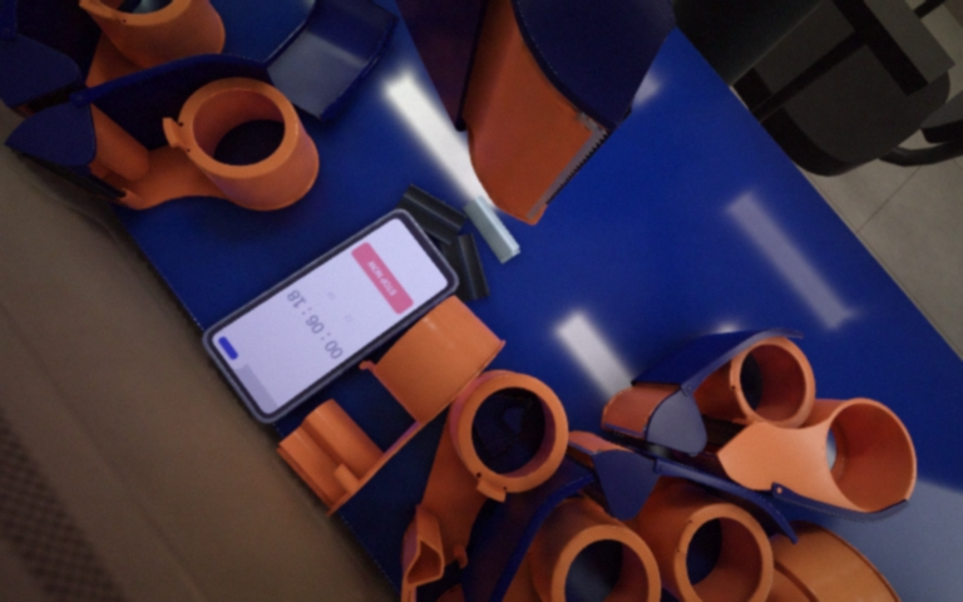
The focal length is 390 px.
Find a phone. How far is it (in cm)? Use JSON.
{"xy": [322, 302], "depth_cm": 28.9}
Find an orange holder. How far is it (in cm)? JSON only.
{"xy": [169, 138], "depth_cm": 24.6}
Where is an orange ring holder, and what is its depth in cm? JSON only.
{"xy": [443, 336], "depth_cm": 23.3}
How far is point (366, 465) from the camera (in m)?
0.26
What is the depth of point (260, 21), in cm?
33.3
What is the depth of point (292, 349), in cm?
27.9
